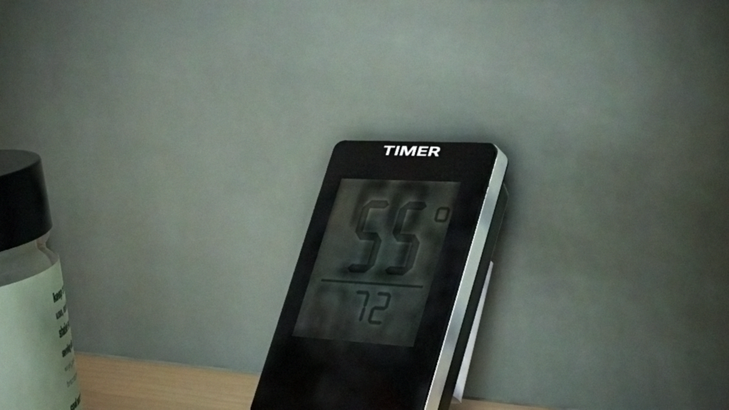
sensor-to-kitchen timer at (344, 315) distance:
55.9 centimeters.
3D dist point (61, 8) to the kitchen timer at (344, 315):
17.8 centimeters.
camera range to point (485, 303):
59.3 centimeters.
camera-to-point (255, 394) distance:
56.2 centimeters.
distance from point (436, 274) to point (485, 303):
4.9 centimeters.
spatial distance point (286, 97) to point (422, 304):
10.4 centimeters.
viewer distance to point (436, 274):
54.8 centimeters.
